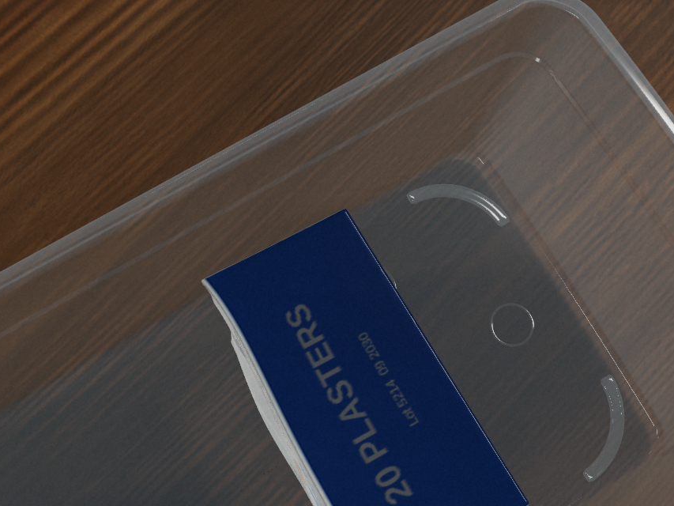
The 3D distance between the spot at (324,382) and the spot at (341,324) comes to 1.3 cm.
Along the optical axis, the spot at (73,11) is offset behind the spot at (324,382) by 12.7 cm.
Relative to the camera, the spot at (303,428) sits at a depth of 25.3 cm.
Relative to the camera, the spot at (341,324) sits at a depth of 25.9 cm.
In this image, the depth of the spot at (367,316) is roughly 26.0 cm.
